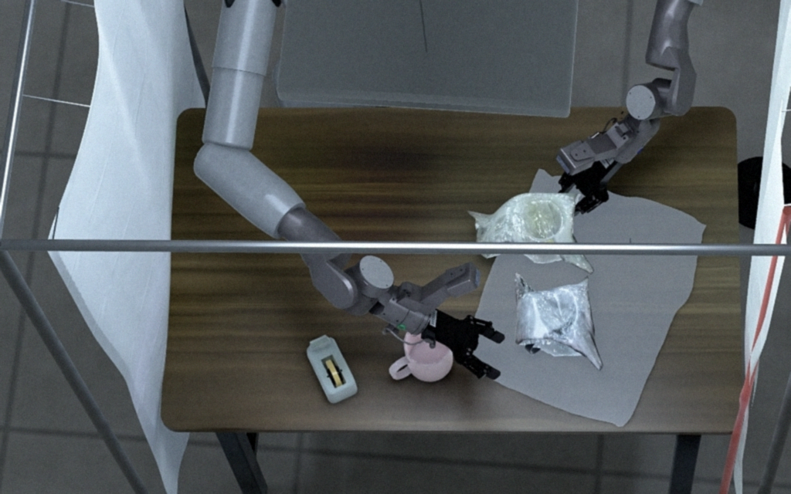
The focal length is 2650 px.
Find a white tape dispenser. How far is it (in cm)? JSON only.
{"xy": [333, 377], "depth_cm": 453.0}
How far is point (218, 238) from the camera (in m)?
4.68
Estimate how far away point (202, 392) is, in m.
4.59
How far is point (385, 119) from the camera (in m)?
4.74
